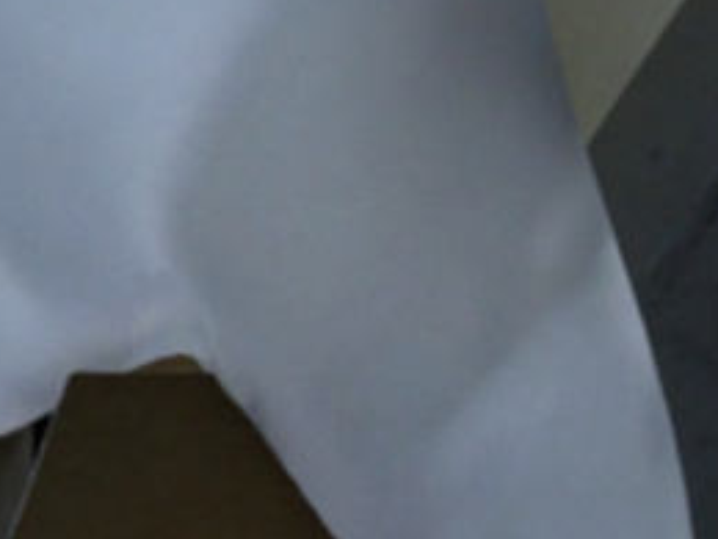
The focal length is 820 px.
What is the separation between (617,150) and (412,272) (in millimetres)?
512

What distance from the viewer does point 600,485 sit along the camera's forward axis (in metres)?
0.159

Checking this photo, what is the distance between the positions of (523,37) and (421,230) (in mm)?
41

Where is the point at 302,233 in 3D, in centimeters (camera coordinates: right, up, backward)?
(-1.2, 0.7, -16.6)

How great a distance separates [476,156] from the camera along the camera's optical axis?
16.6cm

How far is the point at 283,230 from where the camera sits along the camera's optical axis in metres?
0.166

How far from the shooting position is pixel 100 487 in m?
0.169

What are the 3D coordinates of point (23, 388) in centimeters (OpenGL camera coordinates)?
(-9.5, -3.4, -21.9)

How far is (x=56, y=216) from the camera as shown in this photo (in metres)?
0.184

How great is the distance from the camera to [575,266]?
165mm

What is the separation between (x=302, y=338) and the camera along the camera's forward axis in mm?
174

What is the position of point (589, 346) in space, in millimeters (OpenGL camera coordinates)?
(41, -15, -163)

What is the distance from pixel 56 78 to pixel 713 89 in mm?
501

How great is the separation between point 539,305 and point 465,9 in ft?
0.191

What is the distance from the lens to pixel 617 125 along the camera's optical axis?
26.22 inches

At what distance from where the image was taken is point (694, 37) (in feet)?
2.102
